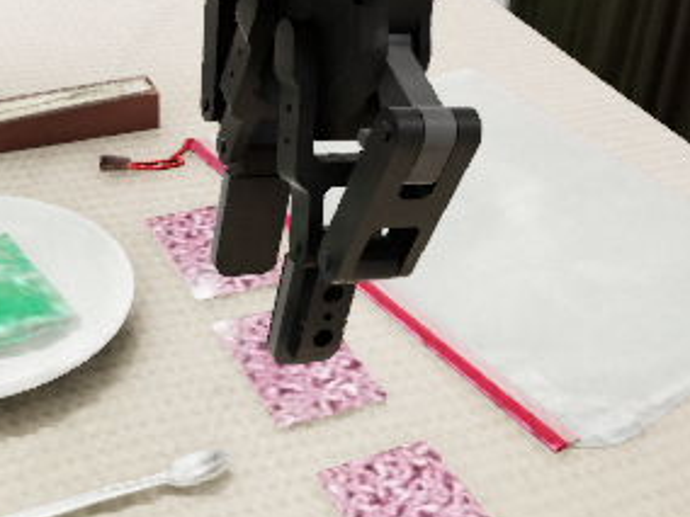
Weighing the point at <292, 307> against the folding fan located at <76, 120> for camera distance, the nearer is the point at <292, 307>.
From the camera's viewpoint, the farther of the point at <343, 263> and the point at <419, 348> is the point at <419, 348>.
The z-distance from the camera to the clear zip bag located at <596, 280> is 27.0 in.
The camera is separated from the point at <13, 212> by 26.7 in.
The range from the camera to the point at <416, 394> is 23.5 in.
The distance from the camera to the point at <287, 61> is 12.9 in.
